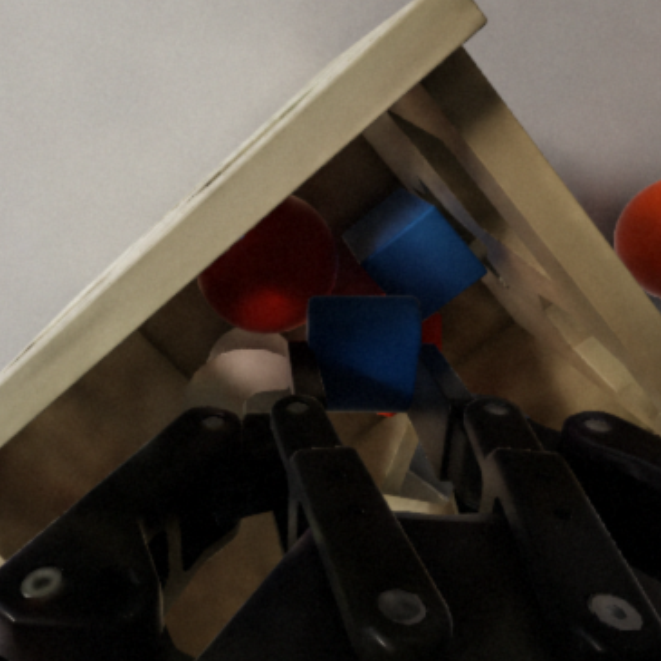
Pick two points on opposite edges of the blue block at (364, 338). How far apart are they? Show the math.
Physical size ≈ 3.4 cm
Opposite edges: (364, 295), (364, 412)
Size in pixels = 412 − 295 = 117 px
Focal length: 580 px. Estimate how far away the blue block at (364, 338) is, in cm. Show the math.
Depth = focal length × physical size / size in pixels = 580 × 3.4 / 117 = 16.9 cm
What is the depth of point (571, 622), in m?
0.069
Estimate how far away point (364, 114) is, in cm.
9.1
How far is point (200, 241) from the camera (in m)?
0.097
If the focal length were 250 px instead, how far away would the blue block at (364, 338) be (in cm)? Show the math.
Depth = focal length × physical size / size in pixels = 250 × 3.4 / 117 = 7.3 cm
